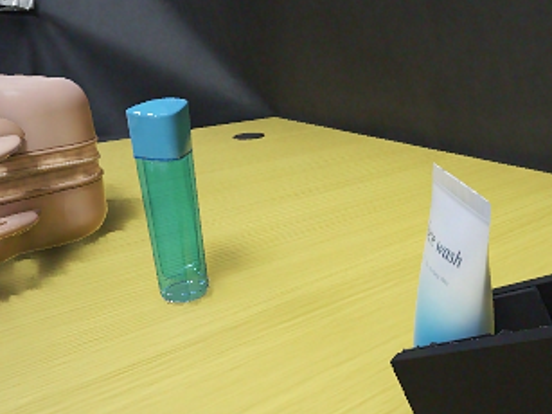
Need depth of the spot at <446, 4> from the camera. Roughly 62 cm
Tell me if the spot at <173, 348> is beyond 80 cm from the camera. No
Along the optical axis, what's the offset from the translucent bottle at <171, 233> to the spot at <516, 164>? Roughly 31 cm
